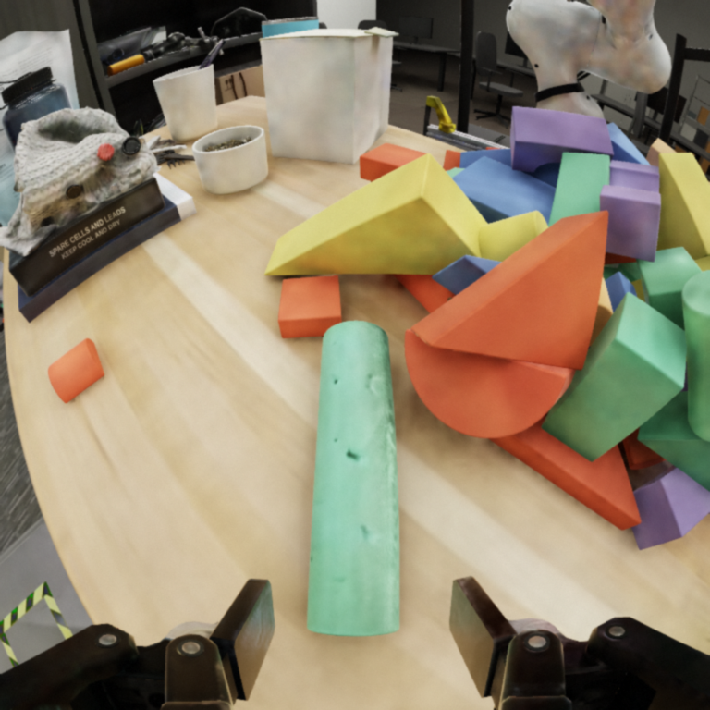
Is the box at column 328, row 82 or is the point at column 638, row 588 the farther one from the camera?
The box at column 328, row 82.
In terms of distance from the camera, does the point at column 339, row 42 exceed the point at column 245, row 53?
Nope.
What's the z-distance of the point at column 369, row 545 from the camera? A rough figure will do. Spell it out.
Thirteen centimetres.
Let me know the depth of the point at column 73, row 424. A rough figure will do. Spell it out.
Nineteen centimetres.
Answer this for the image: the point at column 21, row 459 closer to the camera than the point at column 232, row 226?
Nope.
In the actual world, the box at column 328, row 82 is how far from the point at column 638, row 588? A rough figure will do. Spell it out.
Forty-nine centimetres.
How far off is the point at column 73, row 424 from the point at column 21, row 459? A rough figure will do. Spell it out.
One hundred sixty-four centimetres.
